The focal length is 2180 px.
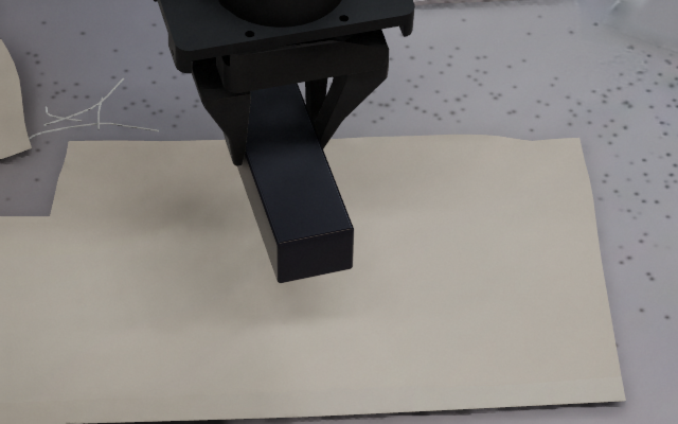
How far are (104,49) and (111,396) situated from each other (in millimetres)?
223

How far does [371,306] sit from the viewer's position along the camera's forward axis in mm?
1000

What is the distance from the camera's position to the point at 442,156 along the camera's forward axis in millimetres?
1065

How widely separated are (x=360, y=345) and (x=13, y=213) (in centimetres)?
18.0

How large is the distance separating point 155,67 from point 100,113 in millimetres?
42

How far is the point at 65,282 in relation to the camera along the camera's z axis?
100.1 centimetres

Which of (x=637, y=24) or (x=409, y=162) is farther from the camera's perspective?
(x=637, y=24)

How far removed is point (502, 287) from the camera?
1.011 m

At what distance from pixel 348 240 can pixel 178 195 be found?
130mm

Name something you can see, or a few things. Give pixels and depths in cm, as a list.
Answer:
- black bar (290, 225): 93.7 cm
- cream sheet (298, 405): 95.9 cm

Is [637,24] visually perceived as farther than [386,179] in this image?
Yes

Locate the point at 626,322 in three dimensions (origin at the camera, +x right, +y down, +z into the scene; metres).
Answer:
(0.132, 0.051, 1.003)

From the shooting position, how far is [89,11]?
1.127 m

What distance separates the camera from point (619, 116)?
1093 mm

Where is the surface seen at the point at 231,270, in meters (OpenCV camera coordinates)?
(-0.050, 0.027, 1.010)

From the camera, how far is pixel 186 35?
2.914 ft

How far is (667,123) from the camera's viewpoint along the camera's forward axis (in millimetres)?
1091

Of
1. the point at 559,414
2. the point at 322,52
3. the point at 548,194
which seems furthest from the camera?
the point at 548,194
